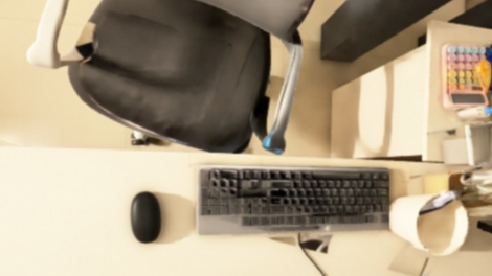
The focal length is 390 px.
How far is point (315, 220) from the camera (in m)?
0.858
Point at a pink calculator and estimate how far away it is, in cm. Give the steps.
Pixel: (460, 86)
Edges: (463, 44), (466, 108)
Span in the image = sqrt((466 - 463)^2 + (108 - 44)^2) = 64 px
Physical span ≈ 16.0 cm
Depth = focal length * physical span / span in the image = 390 * 16.0 / 64 = 97.5 cm
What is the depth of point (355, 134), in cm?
140.5
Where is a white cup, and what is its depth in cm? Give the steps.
Pixel: (432, 237)
Edges: (389, 224), (468, 224)
Span in the image = 468 - 389 = 79 px
Physical span ≈ 16.7 cm
Depth = focal length * physical span / span in the image = 390 * 16.7 / 79 = 82.4 cm
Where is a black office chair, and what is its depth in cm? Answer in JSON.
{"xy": [168, 4], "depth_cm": 101.9}
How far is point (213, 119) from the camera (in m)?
1.074
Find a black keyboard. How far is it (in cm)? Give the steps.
Pixel: (348, 199)
Edges: (196, 199), (389, 199)
Span in the image = 389 - 196 = 193 px
Physical span ≈ 43.8 cm
Depth = focal length * physical span / span in the image = 390 * 43.8 / 193 = 88.5 cm
